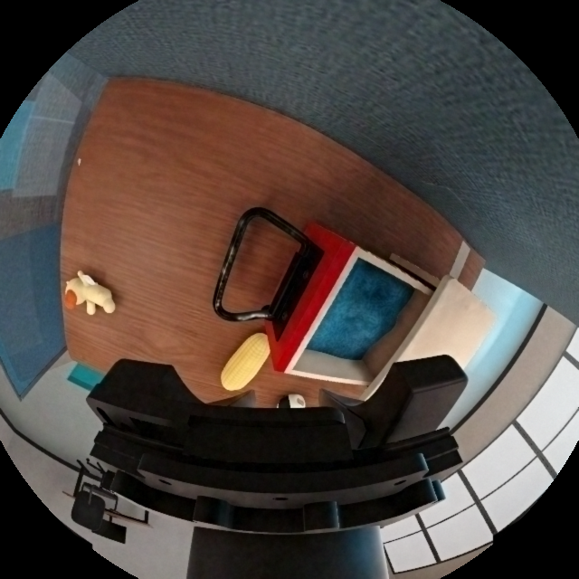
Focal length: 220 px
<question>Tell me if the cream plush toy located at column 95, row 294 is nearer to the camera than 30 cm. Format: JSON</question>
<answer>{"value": true}</answer>
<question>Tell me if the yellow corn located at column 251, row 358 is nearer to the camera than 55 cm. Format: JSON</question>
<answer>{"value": true}</answer>
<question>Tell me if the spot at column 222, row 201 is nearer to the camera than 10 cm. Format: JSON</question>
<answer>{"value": false}</answer>
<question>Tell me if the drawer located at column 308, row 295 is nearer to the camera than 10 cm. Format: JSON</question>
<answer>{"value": false}</answer>
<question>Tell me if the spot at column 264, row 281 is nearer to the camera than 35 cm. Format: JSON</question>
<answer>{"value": true}</answer>
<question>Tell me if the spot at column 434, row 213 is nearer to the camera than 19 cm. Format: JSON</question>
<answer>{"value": false}</answer>
